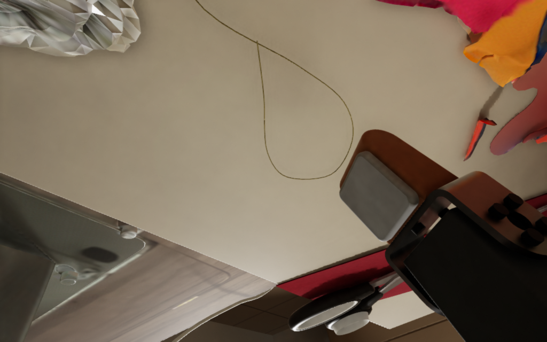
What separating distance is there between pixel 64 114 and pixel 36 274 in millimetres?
203

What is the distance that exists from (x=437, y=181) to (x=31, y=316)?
0.970ft

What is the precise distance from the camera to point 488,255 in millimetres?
73

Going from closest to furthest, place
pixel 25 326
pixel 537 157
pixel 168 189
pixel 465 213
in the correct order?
1. pixel 465 213
2. pixel 168 189
3. pixel 537 157
4. pixel 25 326

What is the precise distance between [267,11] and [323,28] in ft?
0.07

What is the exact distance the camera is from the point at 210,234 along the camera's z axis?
190 millimetres

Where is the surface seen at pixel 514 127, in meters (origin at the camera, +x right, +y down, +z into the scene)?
(0.134, -0.024, 0.167)

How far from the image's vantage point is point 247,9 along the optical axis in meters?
0.10

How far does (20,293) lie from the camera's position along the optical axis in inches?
9.10

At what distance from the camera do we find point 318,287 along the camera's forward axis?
27.6 centimetres

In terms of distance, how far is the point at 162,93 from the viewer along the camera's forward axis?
0.385 feet

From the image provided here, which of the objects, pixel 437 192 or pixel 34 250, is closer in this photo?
pixel 437 192

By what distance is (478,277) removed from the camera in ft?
0.25

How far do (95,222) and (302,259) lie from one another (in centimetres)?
16.6

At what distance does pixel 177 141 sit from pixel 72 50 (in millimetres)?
58

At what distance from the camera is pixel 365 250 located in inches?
9.61

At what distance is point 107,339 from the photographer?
0.41m

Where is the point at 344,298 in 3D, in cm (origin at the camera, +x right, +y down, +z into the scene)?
(6.5, 11.7, 27.6)

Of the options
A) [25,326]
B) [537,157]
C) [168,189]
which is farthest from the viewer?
[25,326]

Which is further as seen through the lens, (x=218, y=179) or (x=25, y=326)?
(x=25, y=326)

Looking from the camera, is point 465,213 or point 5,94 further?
point 5,94

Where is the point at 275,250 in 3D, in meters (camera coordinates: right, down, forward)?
(0.001, 0.058, 0.219)

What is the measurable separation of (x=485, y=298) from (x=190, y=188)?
129 millimetres
